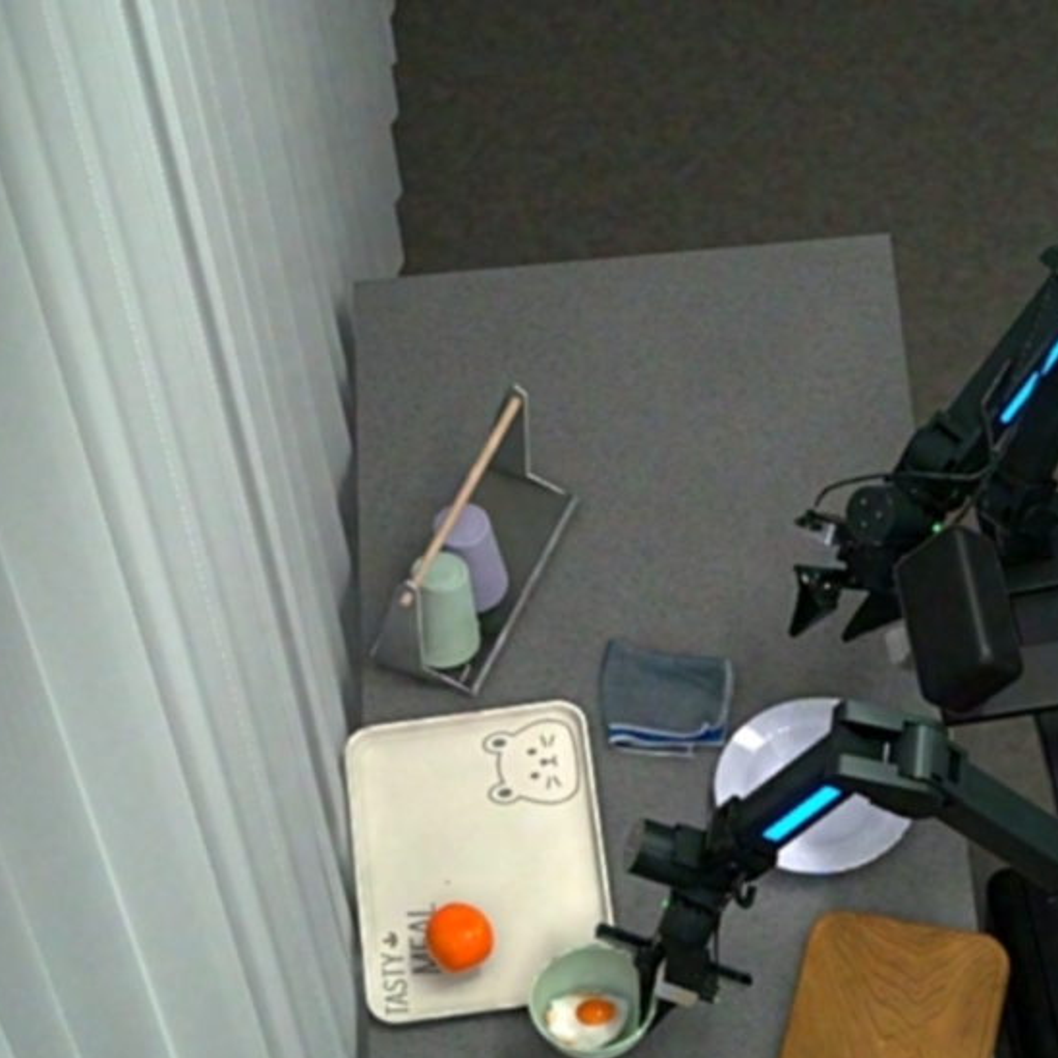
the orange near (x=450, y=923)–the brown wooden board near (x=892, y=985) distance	47 centimeters.
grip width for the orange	7 centimeters.
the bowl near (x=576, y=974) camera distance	401 centimeters.
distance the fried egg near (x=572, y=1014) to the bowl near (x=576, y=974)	5 centimeters.
